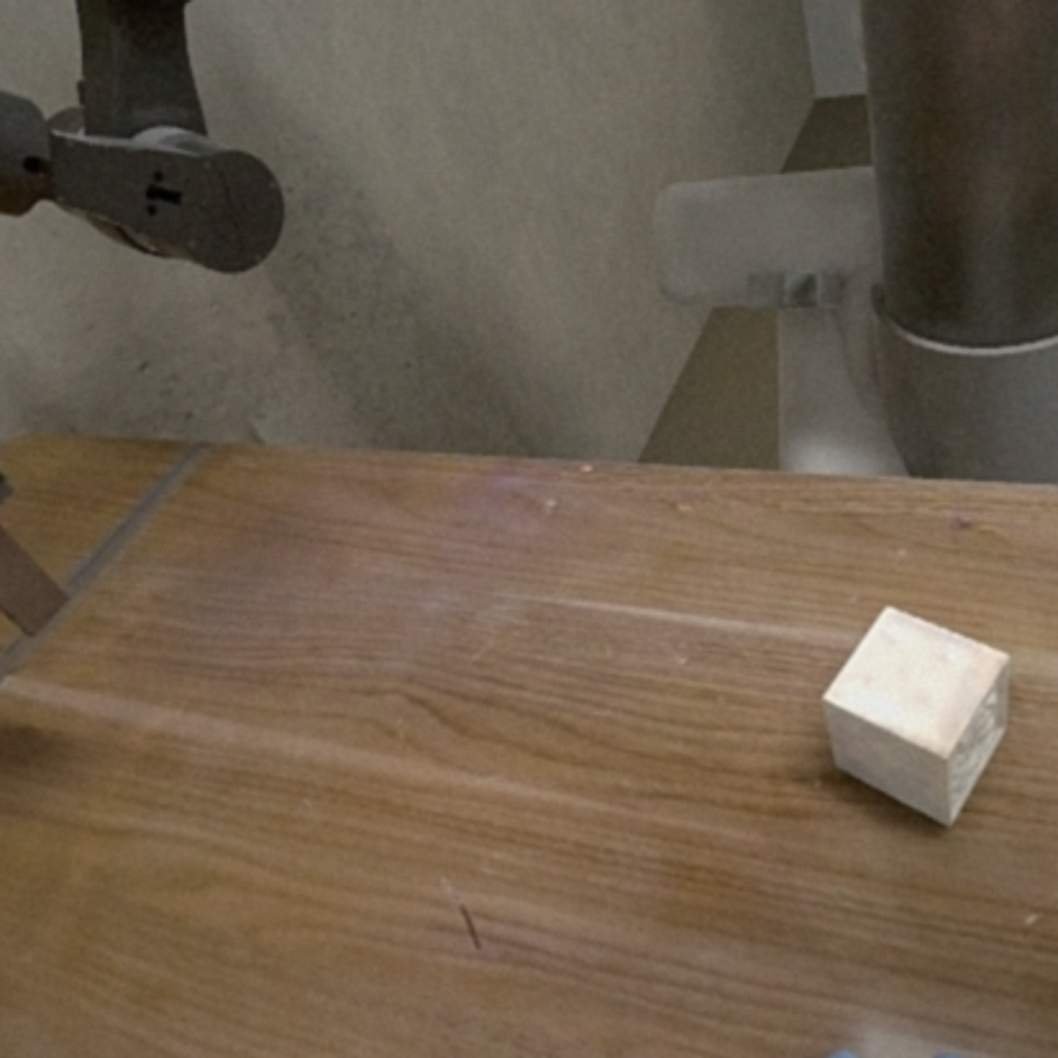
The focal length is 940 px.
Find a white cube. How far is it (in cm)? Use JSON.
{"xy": [913, 677], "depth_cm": 36.1}
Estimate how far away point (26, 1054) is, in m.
0.397
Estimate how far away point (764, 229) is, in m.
0.767
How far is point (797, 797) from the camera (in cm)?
39.4
